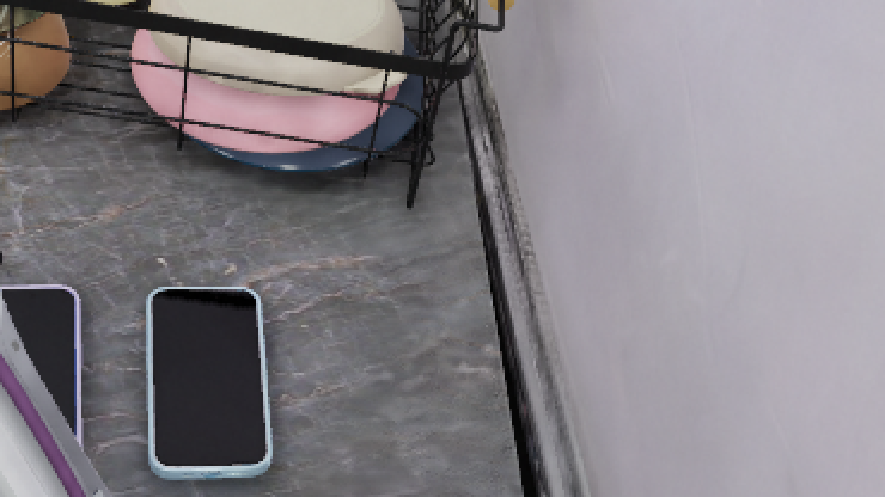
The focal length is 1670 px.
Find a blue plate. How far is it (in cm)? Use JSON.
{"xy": [331, 158], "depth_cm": 120.9}
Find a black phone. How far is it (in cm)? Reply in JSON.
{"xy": [221, 335], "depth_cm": 110.7}
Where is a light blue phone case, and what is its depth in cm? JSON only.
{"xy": [240, 469], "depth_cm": 103.9}
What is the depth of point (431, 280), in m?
1.199
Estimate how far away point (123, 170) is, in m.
1.207
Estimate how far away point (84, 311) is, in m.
1.112
